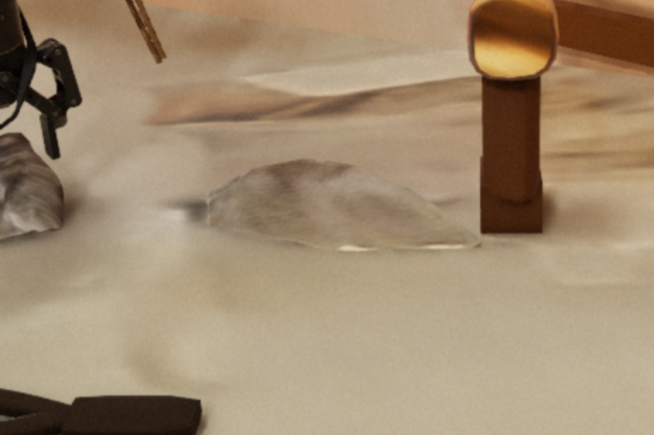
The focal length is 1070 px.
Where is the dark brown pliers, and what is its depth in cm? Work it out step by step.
Pixel: (58, 420)
Edges: (11, 418), (200, 418)
Span in pixels = 200 - 11 = 189 px
Actual span ≈ 11.9 cm
Depth = focal length × actual span / span in pixels = 1070 × 11.9 / 189 = 67.4 cm
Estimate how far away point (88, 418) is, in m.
0.662
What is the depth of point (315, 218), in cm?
89.1
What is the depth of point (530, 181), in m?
0.846
